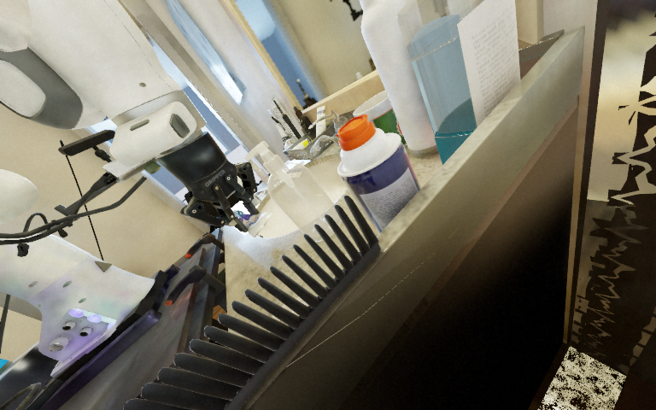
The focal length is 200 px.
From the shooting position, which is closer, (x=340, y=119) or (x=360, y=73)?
(x=360, y=73)

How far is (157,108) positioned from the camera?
8.75 inches

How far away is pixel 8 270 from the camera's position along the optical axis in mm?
348

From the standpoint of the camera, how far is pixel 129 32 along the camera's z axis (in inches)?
7.88

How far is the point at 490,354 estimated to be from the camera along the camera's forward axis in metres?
0.32

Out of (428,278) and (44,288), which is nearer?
(428,278)

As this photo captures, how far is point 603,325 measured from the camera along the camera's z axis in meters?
0.50

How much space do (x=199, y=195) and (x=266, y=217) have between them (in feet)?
0.35

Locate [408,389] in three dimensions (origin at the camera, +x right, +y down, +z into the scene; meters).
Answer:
(0.086, 0.196, 0.209)

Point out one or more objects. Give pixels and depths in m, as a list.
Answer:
- black comb (237,383): 0.108 m

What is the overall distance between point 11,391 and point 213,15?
1400 millimetres

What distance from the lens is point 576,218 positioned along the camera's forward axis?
1.229 feet

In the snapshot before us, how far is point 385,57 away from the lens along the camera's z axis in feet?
0.90

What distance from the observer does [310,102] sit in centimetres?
77.1

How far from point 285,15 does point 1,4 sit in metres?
0.64

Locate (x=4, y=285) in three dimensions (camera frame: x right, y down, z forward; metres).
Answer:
(-0.581, 0.145, 0.351)

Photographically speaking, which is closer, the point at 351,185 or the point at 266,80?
the point at 351,185

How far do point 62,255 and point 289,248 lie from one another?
469 mm
